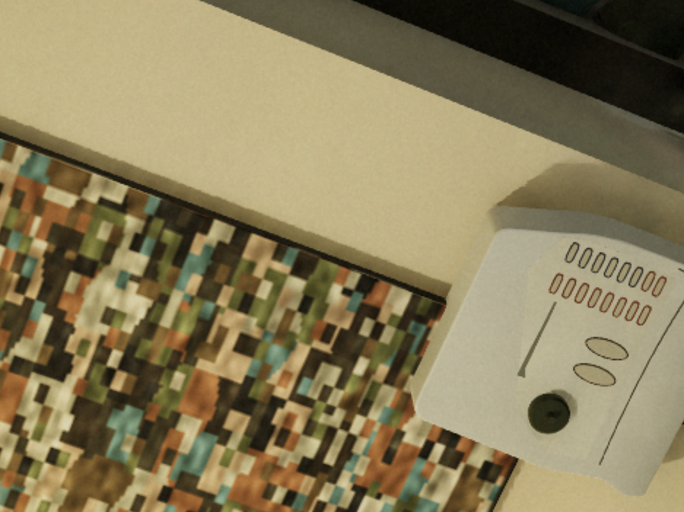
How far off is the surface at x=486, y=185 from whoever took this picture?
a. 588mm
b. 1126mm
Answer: b
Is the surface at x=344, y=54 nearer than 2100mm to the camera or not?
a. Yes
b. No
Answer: a
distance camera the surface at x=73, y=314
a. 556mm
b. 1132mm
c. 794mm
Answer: b
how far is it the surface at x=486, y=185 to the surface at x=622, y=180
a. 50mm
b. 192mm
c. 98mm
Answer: c
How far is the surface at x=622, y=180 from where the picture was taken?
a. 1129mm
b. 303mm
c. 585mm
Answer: a
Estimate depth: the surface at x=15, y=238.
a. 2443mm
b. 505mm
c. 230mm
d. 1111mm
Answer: d
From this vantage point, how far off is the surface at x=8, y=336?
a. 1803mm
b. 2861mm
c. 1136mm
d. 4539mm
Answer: c
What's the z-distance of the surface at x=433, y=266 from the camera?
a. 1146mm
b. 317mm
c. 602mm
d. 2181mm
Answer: a
